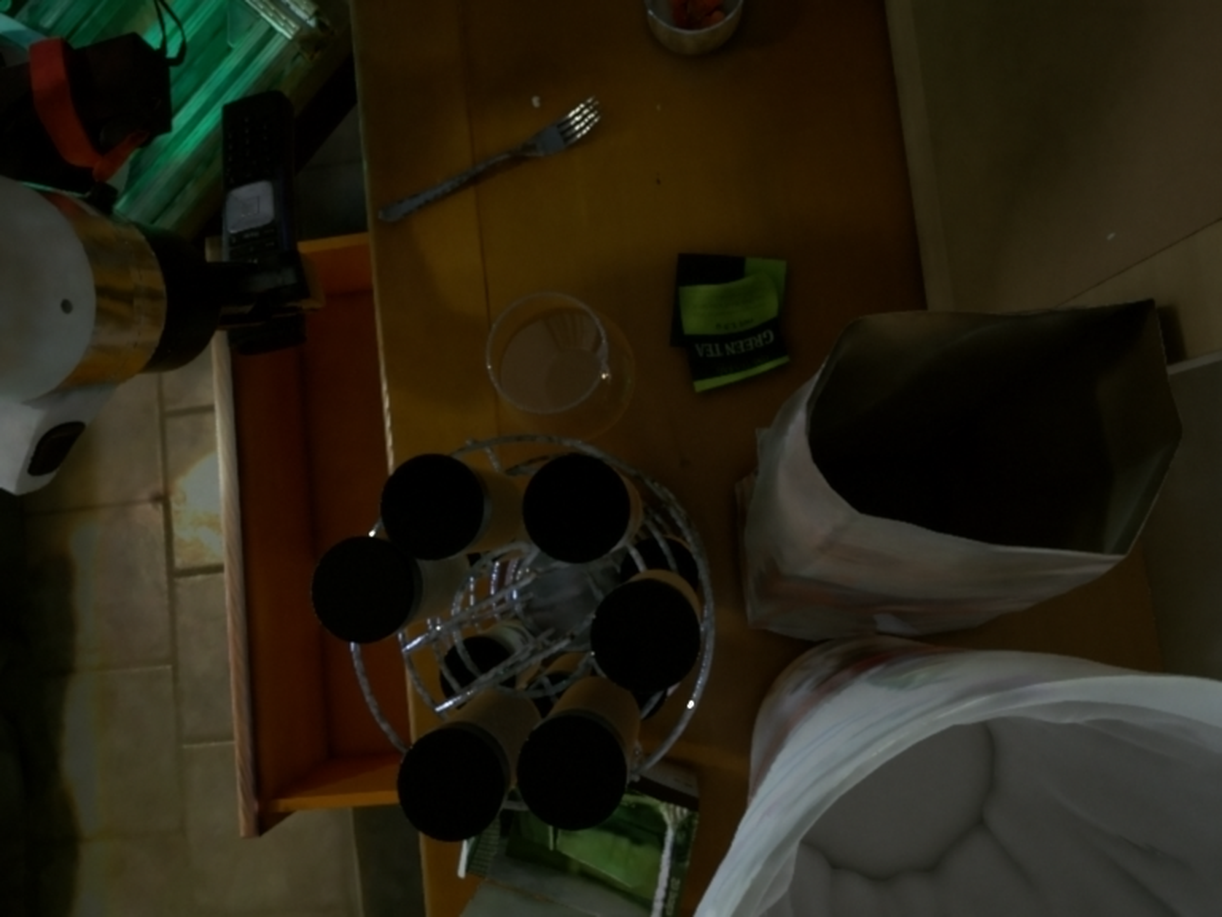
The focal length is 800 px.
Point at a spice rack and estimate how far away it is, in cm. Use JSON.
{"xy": [548, 589], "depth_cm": 55.2}
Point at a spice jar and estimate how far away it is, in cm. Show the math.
Position in the image: (560, 785)
Opposite edges: (533, 729), (628, 776)
Size in the image = sqrt((628 - 533)**2 + (776 - 729)**2) = 106 px
True size ~ 4.2 cm
Depth = focal length * true size / size in the image = 800 * 4.2 / 106 = 31.7 cm
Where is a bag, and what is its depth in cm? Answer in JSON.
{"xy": [1052, 491], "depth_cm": 40.0}
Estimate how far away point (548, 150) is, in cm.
58.4
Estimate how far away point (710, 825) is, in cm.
53.7
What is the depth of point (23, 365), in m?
0.293
